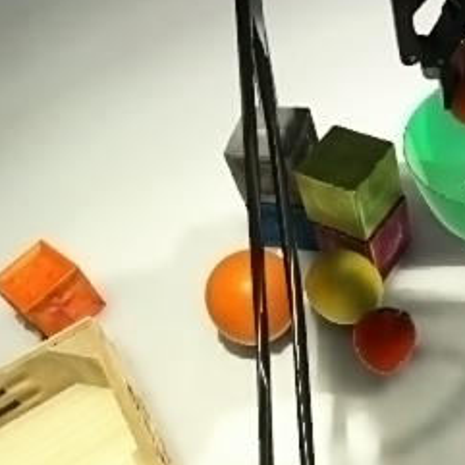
* **the light green cube at pixel <352, 184> measured width:** 8 cm
* **width (the small red fruit at pixel <373, 330>):** 5 cm
* **depth reading for the light green cube at pixel <352, 184>:** 52 cm
* **3D dist the light green cube at pixel <352, 184> to the small red fruit at pixel <373, 330>:** 10 cm
